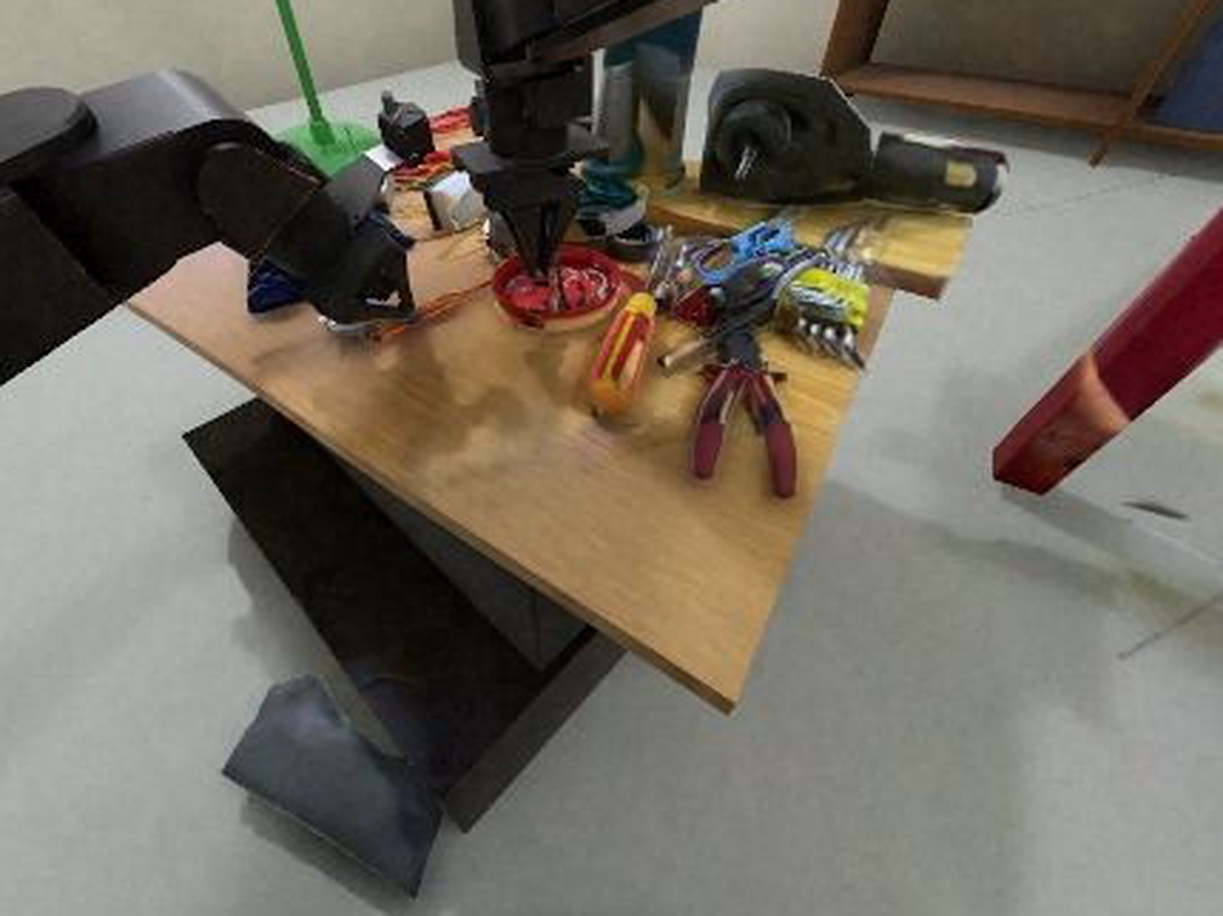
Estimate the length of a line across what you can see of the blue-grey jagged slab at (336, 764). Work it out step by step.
Real span ≈ 19.8 cm
Edge pixels: (255, 713), (437, 829)
Span in pixels = √((437 − 255)² + (829 − 713)²) = 216 px
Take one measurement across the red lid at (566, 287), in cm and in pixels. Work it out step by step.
Real span ≈ 11.3 cm
Edge pixels: (492, 287), (619, 287)
Span in pixels = 619 − 492 = 127 px
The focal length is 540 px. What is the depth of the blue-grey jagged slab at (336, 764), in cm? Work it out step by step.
Distance from the camera = focal length × real span ÷ span in pixels = 540 × 19.8 ÷ 216 = 49.5 cm
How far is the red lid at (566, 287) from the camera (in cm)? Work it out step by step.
Distance from the camera = focal length × real span ÷ span in pixels = 540 × 11.3 ÷ 127 = 48.0 cm
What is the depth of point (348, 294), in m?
0.34
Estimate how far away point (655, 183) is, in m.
0.56
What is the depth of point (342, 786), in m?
0.45
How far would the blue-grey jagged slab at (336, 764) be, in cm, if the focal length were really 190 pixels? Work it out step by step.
Distance from the camera = focal length × real span ÷ span in pixels = 190 × 19.8 ÷ 216 = 17.4 cm
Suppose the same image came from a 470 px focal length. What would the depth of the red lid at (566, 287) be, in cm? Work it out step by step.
Distance from the camera = focal length × real span ÷ span in pixels = 470 × 11.3 ÷ 127 = 41.8 cm
